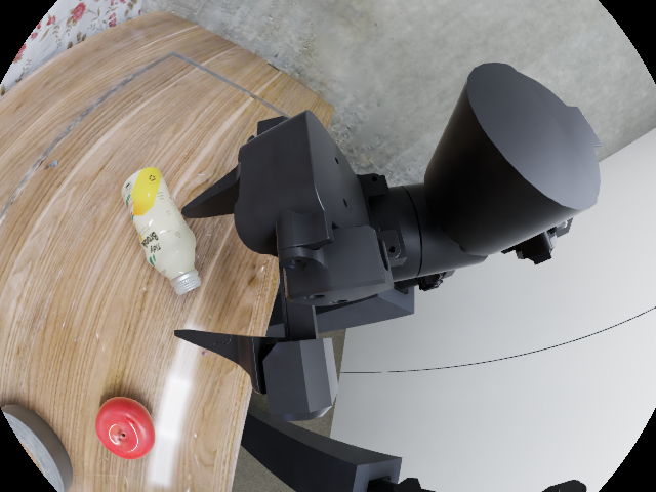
> What distance is the red apple at (126, 427) from the camera at?
144 mm.
> Distance from camera: which is greater, the spot at (129, 270) or the spot at (440, 116)?
The spot at (440, 116).
> How far is the spot at (405, 472) from me, looking through this camera?
730 mm.
> Relative to the spot at (126, 319), how far back does the spot at (235, 83) sit?
273 mm.
> How far away from the viewer does the spot at (196, 424) sit?
238 mm.
> Give me the depth of the spot at (193, 15).
480 mm.
